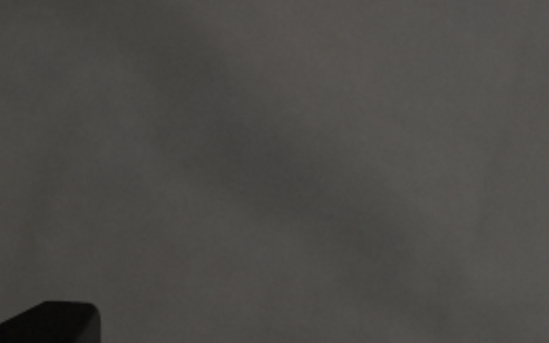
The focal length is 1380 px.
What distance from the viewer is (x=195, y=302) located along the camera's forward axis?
0.230 m

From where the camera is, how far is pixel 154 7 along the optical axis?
0.257 metres

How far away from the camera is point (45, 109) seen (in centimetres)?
25.2

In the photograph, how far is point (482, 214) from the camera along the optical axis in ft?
0.774

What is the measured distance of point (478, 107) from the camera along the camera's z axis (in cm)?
24.9

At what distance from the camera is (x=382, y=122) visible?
24.7 centimetres

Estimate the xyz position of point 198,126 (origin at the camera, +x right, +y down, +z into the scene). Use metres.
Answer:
(-0.013, -0.008, 0.246)

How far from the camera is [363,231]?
23.4 cm

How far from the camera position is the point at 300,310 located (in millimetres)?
226

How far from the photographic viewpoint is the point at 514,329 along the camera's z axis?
223mm

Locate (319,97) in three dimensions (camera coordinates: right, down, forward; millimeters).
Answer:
(8, -13, 248)

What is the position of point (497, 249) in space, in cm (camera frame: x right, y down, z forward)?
(3.8, 1.3, 23.1)
